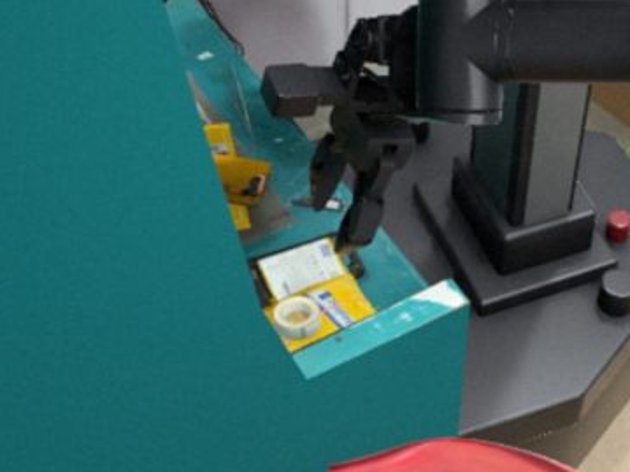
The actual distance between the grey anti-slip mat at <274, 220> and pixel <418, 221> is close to 0.50 m.
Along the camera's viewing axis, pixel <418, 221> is 2.09 m out.
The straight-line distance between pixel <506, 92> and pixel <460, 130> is 0.41 m.
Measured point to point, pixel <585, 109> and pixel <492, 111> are 0.59 m apart.
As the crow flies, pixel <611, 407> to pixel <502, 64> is 1.01 m.
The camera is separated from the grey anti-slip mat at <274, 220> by 1.63 m.
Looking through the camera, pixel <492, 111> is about 1.24 m away.
